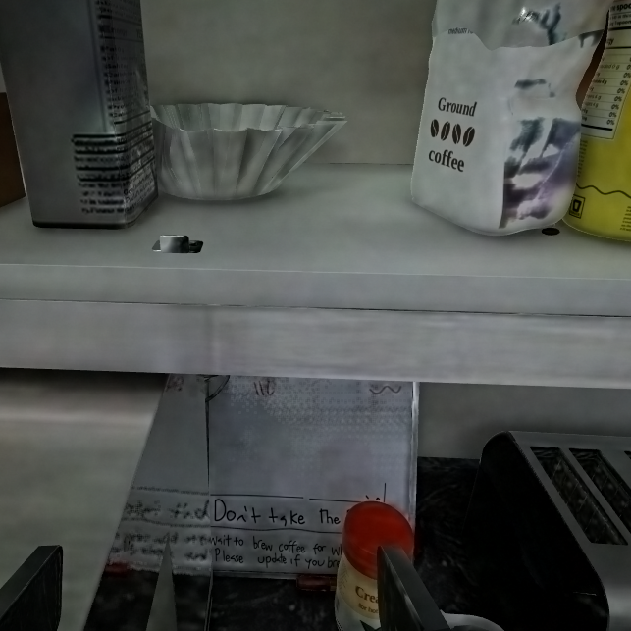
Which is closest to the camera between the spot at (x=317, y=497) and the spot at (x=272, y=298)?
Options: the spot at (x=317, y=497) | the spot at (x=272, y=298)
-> the spot at (x=272, y=298)
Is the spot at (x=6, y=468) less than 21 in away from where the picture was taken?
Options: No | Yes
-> Yes
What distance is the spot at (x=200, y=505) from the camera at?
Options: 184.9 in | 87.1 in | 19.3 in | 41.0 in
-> 19.3 in
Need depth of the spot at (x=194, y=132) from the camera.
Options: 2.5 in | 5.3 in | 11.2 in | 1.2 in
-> 11.2 in
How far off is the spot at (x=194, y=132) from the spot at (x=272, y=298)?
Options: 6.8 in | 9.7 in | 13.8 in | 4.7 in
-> 4.7 in
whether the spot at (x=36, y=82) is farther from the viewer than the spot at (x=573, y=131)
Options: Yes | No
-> No
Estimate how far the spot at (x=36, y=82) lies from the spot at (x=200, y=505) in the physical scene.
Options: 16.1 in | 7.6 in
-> 16.1 in
